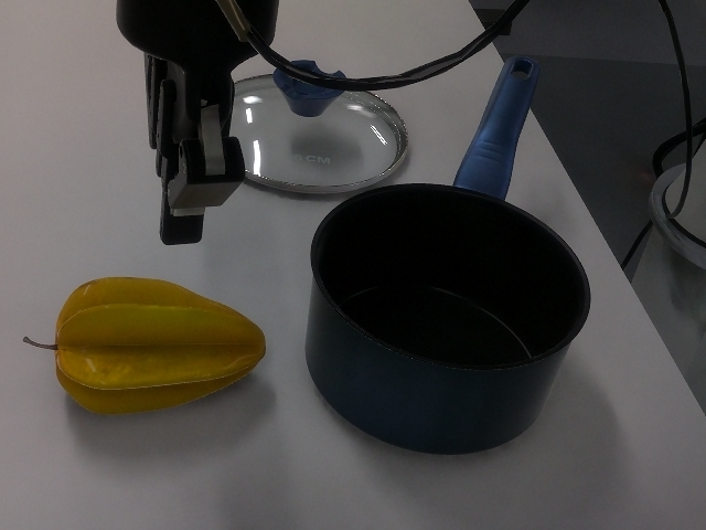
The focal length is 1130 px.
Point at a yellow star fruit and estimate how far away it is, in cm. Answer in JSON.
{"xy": [109, 351], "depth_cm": 65.5}
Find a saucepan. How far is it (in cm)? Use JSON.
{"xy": [460, 369], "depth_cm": 62.8}
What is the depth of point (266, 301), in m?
0.78
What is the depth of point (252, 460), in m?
0.67
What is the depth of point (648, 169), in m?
2.37
